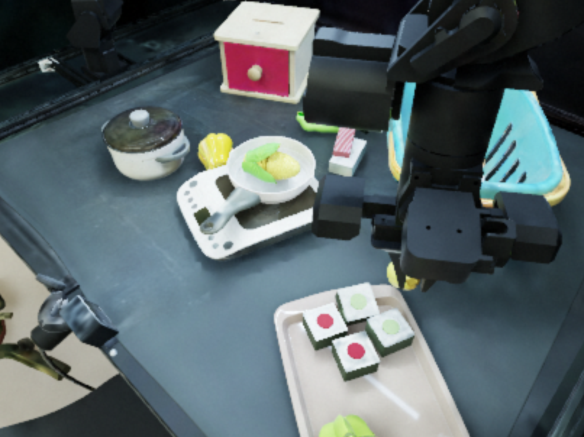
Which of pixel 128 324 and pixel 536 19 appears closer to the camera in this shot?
pixel 536 19

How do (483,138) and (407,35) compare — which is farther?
(483,138)

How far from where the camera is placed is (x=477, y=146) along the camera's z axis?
1.049ft

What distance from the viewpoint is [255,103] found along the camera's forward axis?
0.84 metres

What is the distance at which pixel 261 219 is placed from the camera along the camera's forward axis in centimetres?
59.5

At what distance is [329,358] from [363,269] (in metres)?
0.13

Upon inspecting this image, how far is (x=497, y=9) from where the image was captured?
0.799 feet

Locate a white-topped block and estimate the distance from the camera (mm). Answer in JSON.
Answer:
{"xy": [391, 324], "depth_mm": 500}

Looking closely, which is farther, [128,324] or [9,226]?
[9,226]

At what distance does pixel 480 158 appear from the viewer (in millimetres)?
329

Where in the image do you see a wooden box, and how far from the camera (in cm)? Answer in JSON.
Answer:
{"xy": [257, 54], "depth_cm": 79.5}

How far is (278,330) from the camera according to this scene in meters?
0.51

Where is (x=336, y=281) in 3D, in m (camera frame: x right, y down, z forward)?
(0.054, 0.076, 0.570)

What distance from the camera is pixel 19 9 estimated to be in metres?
0.90

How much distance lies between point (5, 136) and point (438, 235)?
74.5cm

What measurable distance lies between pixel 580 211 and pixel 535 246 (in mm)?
374

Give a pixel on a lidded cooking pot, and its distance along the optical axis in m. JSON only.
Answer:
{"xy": [158, 170], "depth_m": 0.678}

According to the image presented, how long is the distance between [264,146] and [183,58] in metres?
0.46

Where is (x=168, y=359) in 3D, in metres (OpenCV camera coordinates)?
(-0.131, 0.150, 0.498)

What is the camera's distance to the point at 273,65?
2.634 feet
